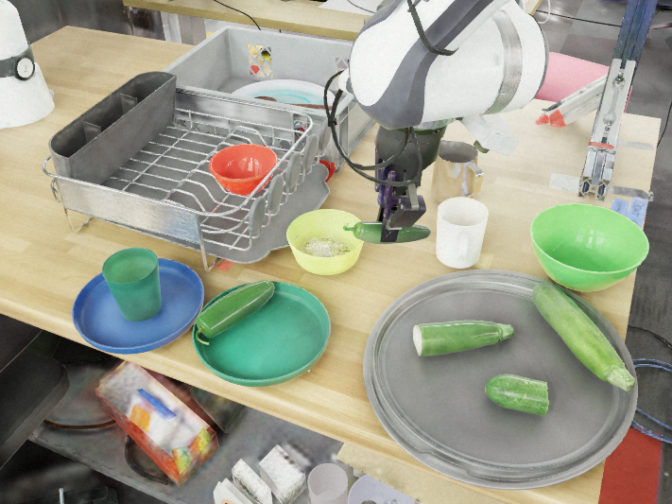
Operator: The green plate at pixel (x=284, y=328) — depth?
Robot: That's 93.4 cm.
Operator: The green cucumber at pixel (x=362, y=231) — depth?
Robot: That's 84.6 cm.
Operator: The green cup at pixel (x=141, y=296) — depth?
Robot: That's 91.1 cm.
